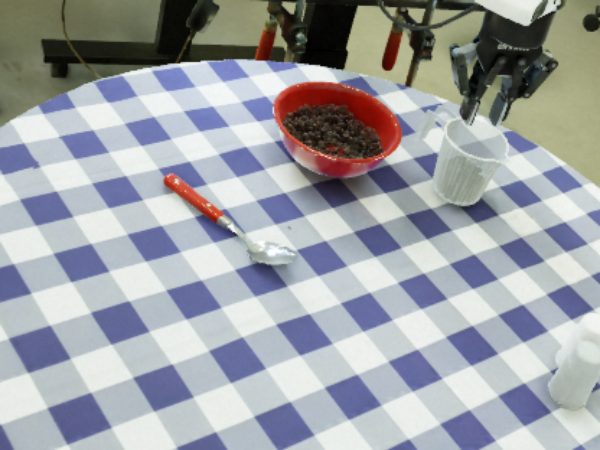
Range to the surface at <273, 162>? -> Approximately 1.29 m.
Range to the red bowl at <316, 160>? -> Approximately 1.25 m.
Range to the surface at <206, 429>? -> Approximately 0.99 m.
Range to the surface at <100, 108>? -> Approximately 1.30 m.
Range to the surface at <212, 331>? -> Approximately 1.07 m.
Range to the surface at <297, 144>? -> Approximately 1.24 m.
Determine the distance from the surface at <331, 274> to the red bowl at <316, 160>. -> It comes to 0.15 m.
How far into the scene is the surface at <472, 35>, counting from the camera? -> 3.16 m from the camera.
